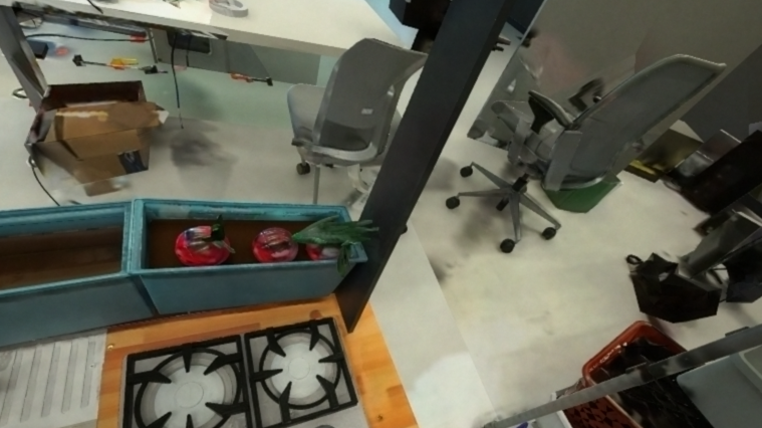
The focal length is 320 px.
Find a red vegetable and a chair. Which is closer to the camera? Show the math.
Red vegetable: pixel (276, 238), depth ≈ 36.9 cm
Chair: pixel (356, 85), depth ≈ 85.7 cm
Compare the depths: 36.9 < 85.7
Answer: red vegetable
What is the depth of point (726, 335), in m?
0.77
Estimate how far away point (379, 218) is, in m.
0.38
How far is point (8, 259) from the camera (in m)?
0.34
